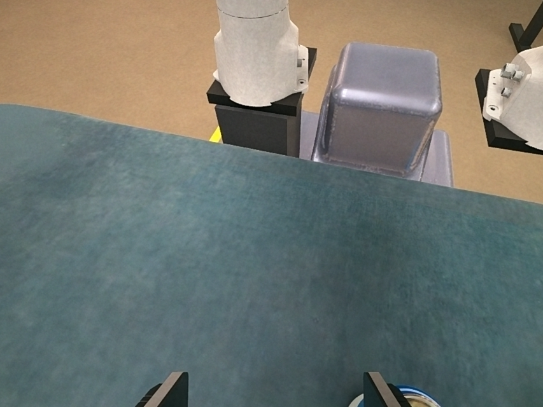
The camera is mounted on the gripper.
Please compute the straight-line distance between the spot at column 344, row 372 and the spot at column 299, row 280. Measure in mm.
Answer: approx. 109 millimetres
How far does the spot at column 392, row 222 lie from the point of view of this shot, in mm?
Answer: approx. 407 millimetres
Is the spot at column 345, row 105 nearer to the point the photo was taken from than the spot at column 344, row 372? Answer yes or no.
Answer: no
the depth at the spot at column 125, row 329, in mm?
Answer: approx. 346 millimetres
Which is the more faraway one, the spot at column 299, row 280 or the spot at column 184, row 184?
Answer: the spot at column 184, row 184
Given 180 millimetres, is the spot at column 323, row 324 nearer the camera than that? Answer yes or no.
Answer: no
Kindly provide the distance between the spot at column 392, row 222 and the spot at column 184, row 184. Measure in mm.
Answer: approx. 308 millimetres
